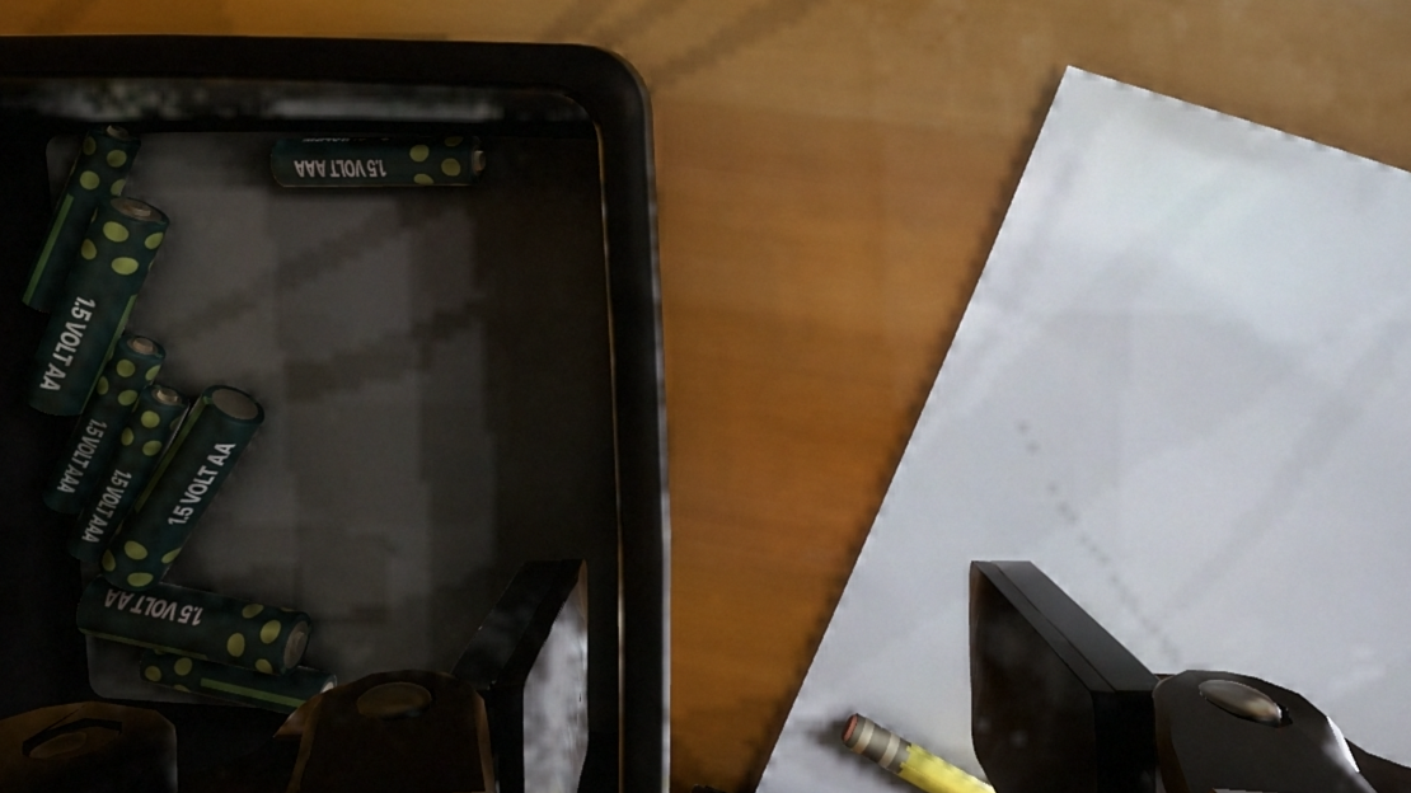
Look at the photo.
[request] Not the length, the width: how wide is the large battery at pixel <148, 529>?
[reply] 0.6 inches
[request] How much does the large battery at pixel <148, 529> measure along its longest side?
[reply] 2.0 inches
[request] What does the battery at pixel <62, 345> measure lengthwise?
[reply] 2.0 inches
